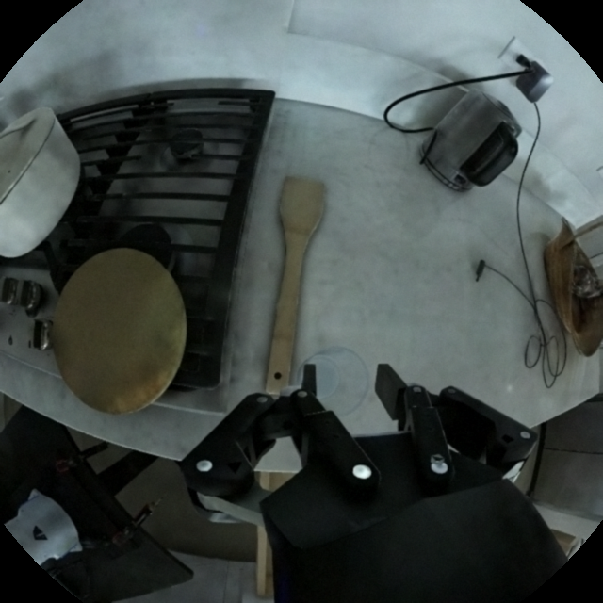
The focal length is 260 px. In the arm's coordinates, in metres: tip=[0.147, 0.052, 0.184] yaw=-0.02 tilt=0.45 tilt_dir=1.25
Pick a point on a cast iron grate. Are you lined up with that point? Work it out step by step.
Cast iron grate: at (229, 223)
Spot straight below the gripper: (309, 370)
Gap right in the picture ≈ -0.103 m
Gap up in the picture ≈ 0.155 m
Picture right, in the arm's axes = (cos(yaw), sin(yaw)) = (cos(-0.02), sin(-0.02)) = (1.000, -0.020)
Picture up, in the arm's axes = (-sin(yaw), cos(yaw)) = (0.020, 1.000)
Move = gap right · picture right + gap up · picture up = -0.103 · (1.000, -0.020) + 0.155 · (0.020, 1.000) = (-0.100, 0.157) m
Goal = tip + move = (0.147, 0.052) + (-0.100, 0.157) = (0.047, 0.209) m
Length of the move = √((-0.100)² + 0.157²) = 0.186 m
Lined up (within 0.02 m)? 0.186 ≥ 0.02, so no
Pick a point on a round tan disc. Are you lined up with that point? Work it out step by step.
Round tan disc: at (104, 367)
Spot straight below the gripper: (309, 370)
Gap right in the picture ≈ -0.221 m
Gap up in the picture ≈ -0.014 m
Picture right, in the arm's axes = (cos(yaw), sin(yaw)) = (cos(-0.02), sin(-0.02)) = (1.000, -0.020)
Picture up, in the arm's axes = (-sin(yaw), cos(yaw)) = (0.020, 1.000)
Move = gap right · picture right + gap up · picture up = -0.221 · (1.000, -0.020) + (-0.014) · (0.020, 1.000) = (-0.221, -0.010) m
Goal = tip + move = (0.147, 0.052) + (-0.221, -0.010) = (-0.074, 0.042) m
Length of the move = √((-0.221)² + (-0.010)²) = 0.221 m
Lined up (within 0.02 m)? 0.221 ≥ 0.02, so no
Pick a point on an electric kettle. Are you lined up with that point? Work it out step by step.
Electric kettle: at (464, 143)
Spot straight below the gripper: (309, 370)
Gap right in the picture ≈ 0.249 m
Gap up in the picture ≈ 0.355 m
Picture right, in the arm's axes = (cos(yaw), sin(yaw)) = (cos(-0.02), sin(-0.02)) = (1.000, -0.020)
Picture up, in the arm's axes = (-sin(yaw), cos(yaw)) = (0.020, 1.000)
Move = gap right · picture right + gap up · picture up = 0.249 · (1.000, -0.020) + 0.355 · (0.020, 1.000) = (0.256, 0.350) m
Goal = tip + move = (0.147, 0.052) + (0.256, 0.350) = (0.403, 0.402) m
Length of the move = √(0.256² + 0.350²) = 0.434 m
Lined up (within 0.02 m)? 0.434 ≥ 0.02, so no
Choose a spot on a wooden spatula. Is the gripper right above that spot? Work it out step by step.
Wooden spatula: at (297, 208)
Spot straight below the gripper: (309, 370)
Gap right in the picture ≈ -0.022 m
Gap up in the picture ≈ 0.211 m
Picture right, in the arm's axes = (cos(yaw), sin(yaw)) = (cos(-0.02), sin(-0.02)) = (1.000, -0.020)
Picture up, in the arm's axes = (-sin(yaw), cos(yaw)) = (0.020, 1.000)
Move = gap right · picture right + gap up · picture up = -0.022 · (1.000, -0.020) + 0.211 · (0.020, 1.000) = (-0.018, 0.211) m
Goal = tip + move = (0.147, 0.052) + (-0.018, 0.211) = (0.129, 0.263) m
Length of the move = √((-0.018)² + 0.211²) = 0.212 m
Lined up (within 0.02 m)? 0.212 ≥ 0.02, so no
